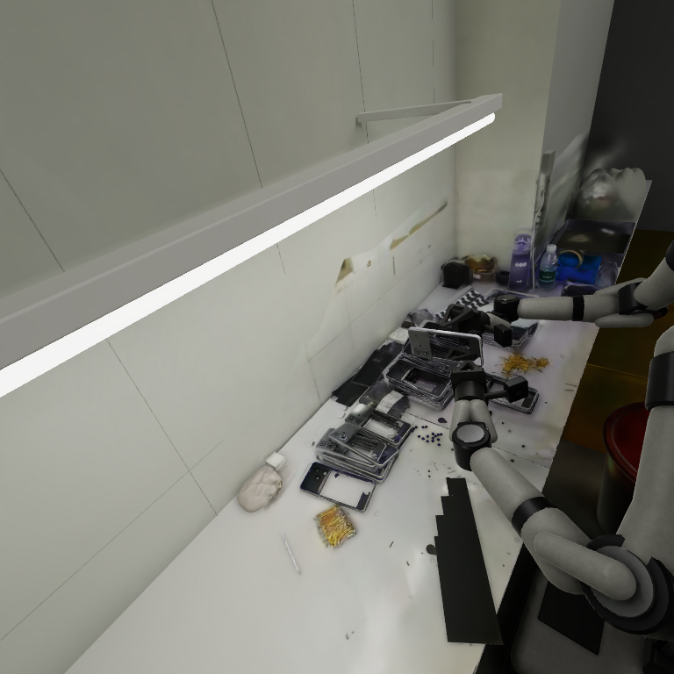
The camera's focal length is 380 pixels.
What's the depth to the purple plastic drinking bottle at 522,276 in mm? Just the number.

1466

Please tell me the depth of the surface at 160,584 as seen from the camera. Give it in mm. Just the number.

807

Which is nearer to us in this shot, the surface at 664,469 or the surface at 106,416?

surface at 664,469

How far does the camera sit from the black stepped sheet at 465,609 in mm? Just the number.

679

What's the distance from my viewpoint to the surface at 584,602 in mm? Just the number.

1107

